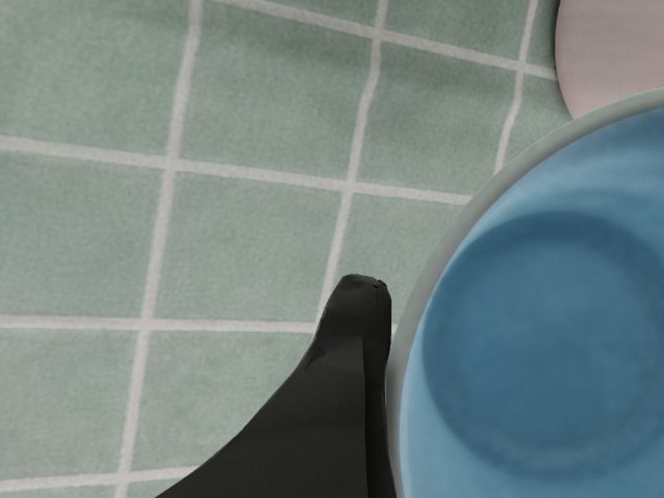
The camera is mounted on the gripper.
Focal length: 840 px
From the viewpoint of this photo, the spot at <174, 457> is 21.2 cm away.
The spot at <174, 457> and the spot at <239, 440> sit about 14.8 cm from each other.
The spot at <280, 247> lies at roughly 21.0 cm from the camera.
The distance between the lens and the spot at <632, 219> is 15.6 cm.
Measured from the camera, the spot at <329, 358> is 8.9 cm away.
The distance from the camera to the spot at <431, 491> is 11.5 cm.
